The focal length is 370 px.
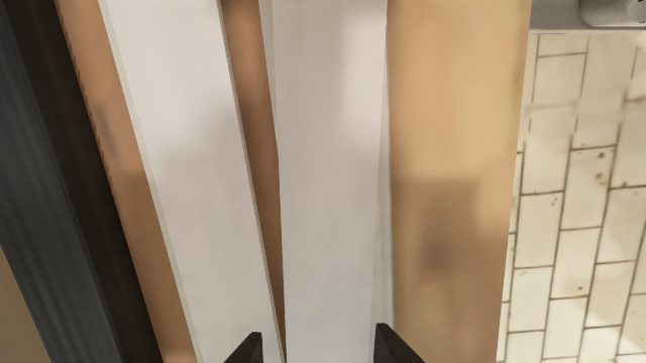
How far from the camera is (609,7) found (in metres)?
0.604

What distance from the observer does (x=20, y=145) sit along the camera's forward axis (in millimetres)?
90

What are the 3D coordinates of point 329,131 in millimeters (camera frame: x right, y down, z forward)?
(2, -13, 96)

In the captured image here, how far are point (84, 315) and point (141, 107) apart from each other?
0.063 metres

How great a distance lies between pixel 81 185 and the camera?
0.100m

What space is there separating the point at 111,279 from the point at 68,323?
0.056ft

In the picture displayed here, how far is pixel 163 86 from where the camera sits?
0.318ft

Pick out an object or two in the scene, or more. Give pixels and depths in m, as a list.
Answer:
- long white strip (317, 156): 0.098 m

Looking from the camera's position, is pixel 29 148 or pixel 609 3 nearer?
pixel 29 148

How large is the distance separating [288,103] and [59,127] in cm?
5.9

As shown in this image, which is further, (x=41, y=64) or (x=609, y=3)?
(x=609, y=3)

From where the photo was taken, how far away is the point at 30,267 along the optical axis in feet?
0.332

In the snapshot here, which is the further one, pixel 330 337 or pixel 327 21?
pixel 330 337

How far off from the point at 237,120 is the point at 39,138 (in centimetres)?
4.7

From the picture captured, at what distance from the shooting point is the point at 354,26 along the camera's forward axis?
0.287ft

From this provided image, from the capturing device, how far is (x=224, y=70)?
0.096 m

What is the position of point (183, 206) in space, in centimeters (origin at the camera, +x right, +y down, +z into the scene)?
(-4.1, 0.7, 10.9)

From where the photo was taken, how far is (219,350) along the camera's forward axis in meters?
0.127
